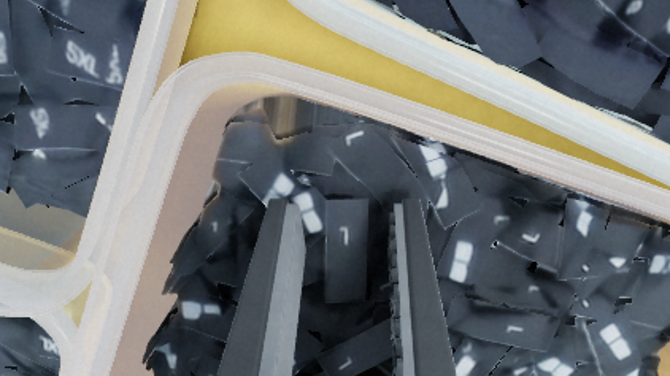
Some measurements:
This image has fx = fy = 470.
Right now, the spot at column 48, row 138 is 8.1 cm from the gripper tips.
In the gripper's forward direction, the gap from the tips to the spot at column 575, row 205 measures 0.6 cm.
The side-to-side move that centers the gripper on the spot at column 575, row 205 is 6.1 cm right.
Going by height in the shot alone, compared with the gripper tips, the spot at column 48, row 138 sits higher.
